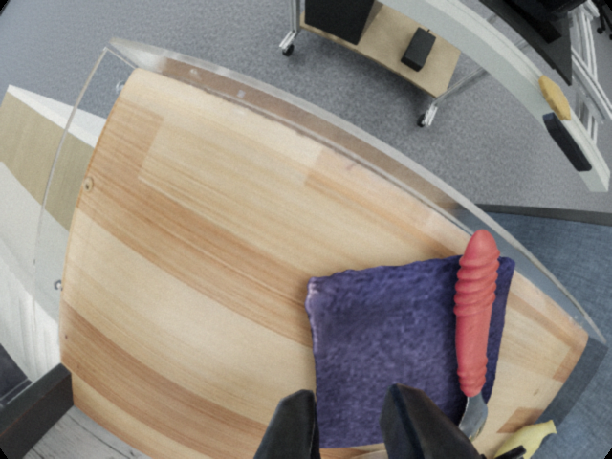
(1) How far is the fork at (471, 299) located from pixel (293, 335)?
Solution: Somewhere around 76mm.
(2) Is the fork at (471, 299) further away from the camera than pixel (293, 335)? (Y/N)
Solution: N
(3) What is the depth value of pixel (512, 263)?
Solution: Pixel (512, 263) sits about 96mm away.
